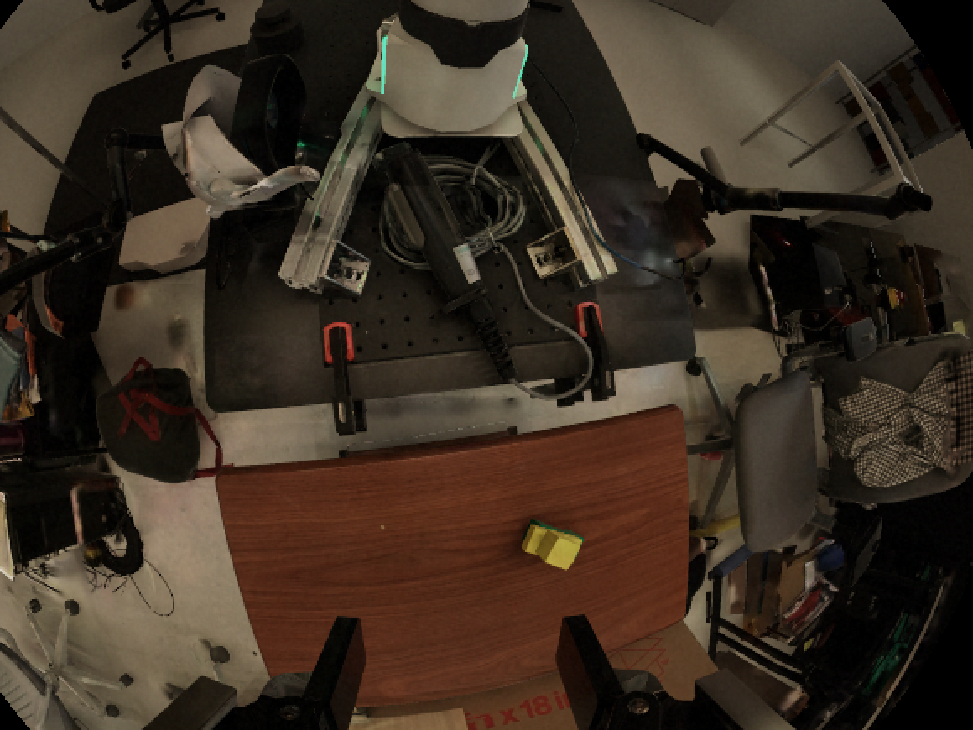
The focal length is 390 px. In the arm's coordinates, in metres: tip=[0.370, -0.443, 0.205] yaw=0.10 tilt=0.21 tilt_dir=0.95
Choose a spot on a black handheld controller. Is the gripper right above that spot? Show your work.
Black handheld controller: pixel (425, 235)
Spot straight below the gripper: (416, 477)
Offset right in the image ≈ 0.002 m
Offset up in the image ≈ 0.234 m
Image right, in the arm's axes = (cos(yaw), sin(yaw)) = (cos(0.10), sin(0.10)) = (0.995, 0.100)
Image up, in the arm's axes = (-sin(yaw), cos(yaw)) = (-0.100, 0.995)
Move = offset right × image right + offset up × image up = 0.002 × (0.995, 0.100) + 0.234 × (-0.100, 0.995) = (-0.021, 0.233) m
Goal = tip + move = (0.370, -0.443) + (-0.021, 0.233) = (0.349, -0.210) m
Length of the move = √((-0.021)² + 0.233²) = 0.234 m
Lined up (within 0.02 m)? 0.234 ≥ 0.02, so no
